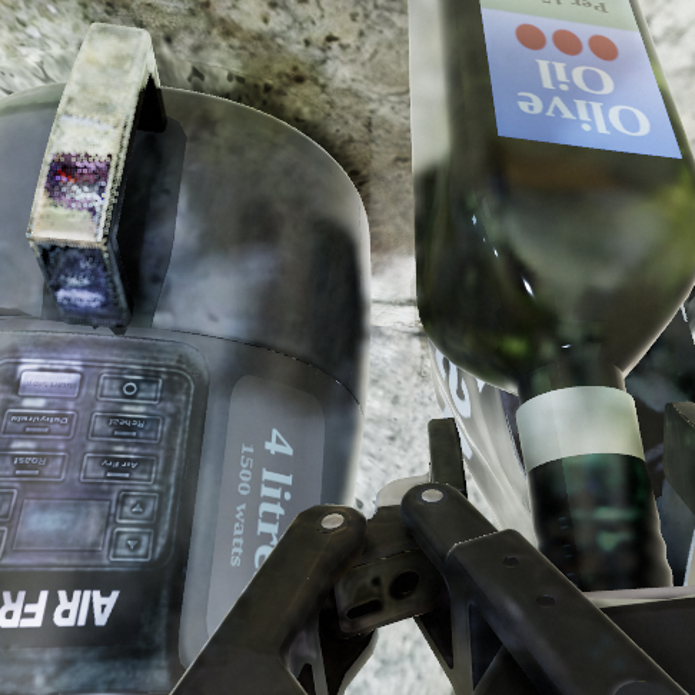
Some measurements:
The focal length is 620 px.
Prompt: Report the depth value at the black air fryer at pixel x=140, y=395. (Unit: centimeters)
Response: 28.4

Prompt: Report the depth value at the dark glass oil bottle at pixel x=515, y=222. (Unit: centimeters)
Response: 15.0

Prompt: Report the depth value at pixel x=679, y=624. (Unit: centimeters)
Response: 8.1

Prompt: Report the depth value at pixel x=489, y=273. (Unit: centimeters)
Response: 15.5

Prompt: Report the depth value at pixel x=424, y=366. (Unit: centimeters)
Response: 60.3

Prompt: Report the depth value at pixel x=30, y=682. (Unit: centimeters)
Response: 24.2

